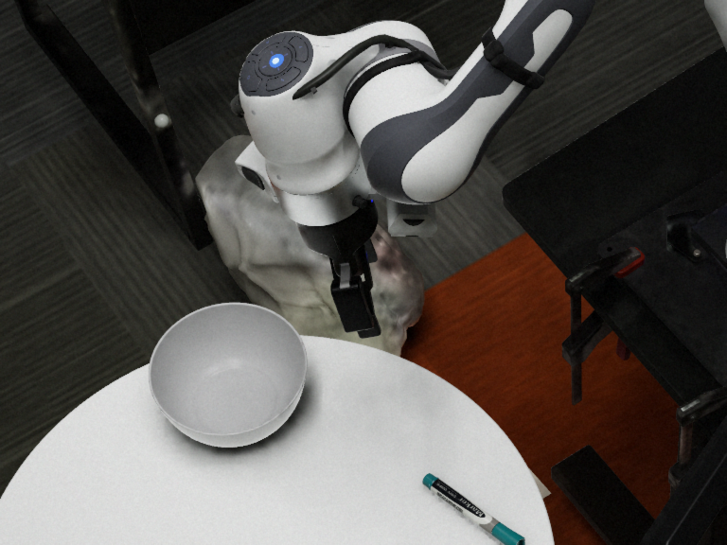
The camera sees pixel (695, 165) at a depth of two hundred sixty-three centimetres.
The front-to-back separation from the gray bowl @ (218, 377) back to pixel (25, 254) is one hundred six centimetres.
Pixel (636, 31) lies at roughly three hundred seventy-four centimetres from the camera.
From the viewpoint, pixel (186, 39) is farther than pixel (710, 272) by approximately one hundred twenty-nine centimetres.
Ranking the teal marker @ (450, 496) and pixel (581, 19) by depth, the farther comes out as the teal marker @ (450, 496).
